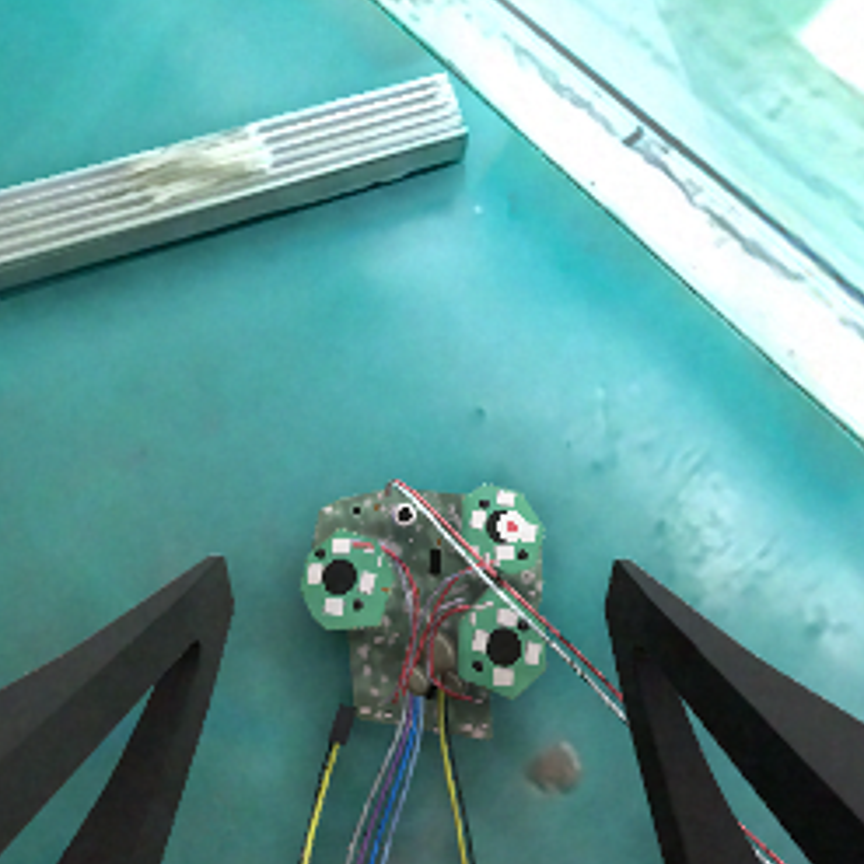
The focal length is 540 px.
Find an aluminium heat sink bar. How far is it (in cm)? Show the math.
Pixel: (407, 124)
Edge pixels: (201, 136), (227, 233)
Apparent span = sqrt((227 - 201)**2 + (233 - 136)**2) = 100 px
Physical span ~ 2.9 cm
Depth = focal length * physical span / apparent span = 540 * 2.9 / 100 = 15.7 cm
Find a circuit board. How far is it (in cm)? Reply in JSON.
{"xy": [432, 645], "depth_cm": 12.0}
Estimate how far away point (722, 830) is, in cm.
7.8
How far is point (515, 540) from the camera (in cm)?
12.2
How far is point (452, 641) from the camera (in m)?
0.124
